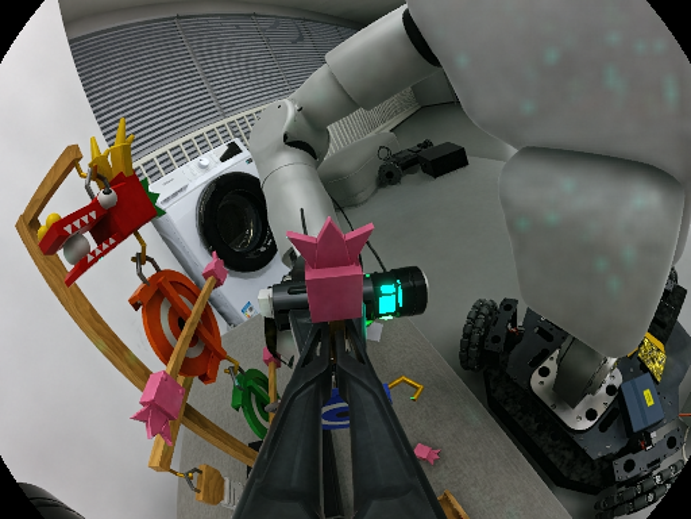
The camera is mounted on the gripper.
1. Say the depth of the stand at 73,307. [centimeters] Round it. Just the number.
12
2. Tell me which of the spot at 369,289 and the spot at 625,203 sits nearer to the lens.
spot at 625,203
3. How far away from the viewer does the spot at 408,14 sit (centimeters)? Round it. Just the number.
19
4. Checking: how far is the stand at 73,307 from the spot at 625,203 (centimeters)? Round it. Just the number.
35
